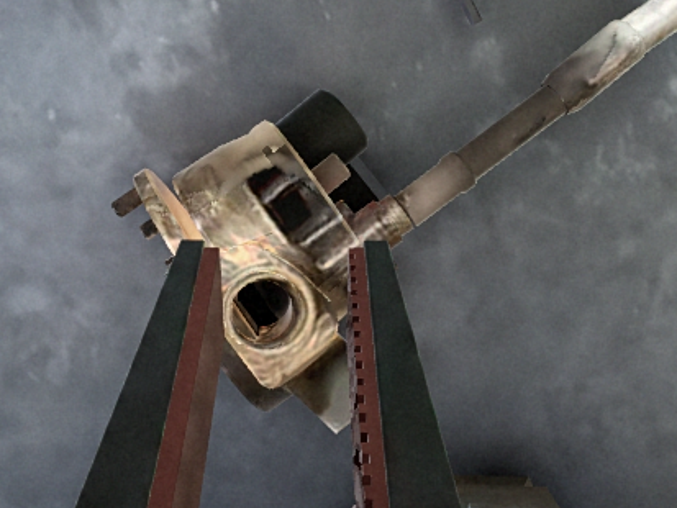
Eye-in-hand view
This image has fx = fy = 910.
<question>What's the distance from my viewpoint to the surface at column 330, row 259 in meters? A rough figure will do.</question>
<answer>about 0.22 meters</answer>
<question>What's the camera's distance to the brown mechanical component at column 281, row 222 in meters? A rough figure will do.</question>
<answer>about 0.21 meters</answer>
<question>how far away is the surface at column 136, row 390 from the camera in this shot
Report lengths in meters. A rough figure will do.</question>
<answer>about 0.13 meters</answer>
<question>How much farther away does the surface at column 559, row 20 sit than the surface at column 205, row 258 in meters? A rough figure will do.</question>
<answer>about 0.09 meters</answer>
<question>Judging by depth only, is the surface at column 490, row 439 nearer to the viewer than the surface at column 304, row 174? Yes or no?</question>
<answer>no</answer>
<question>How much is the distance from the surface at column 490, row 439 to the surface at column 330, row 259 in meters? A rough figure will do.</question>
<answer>about 0.10 meters</answer>
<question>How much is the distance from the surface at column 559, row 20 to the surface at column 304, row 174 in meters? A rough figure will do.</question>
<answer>about 0.10 meters</answer>
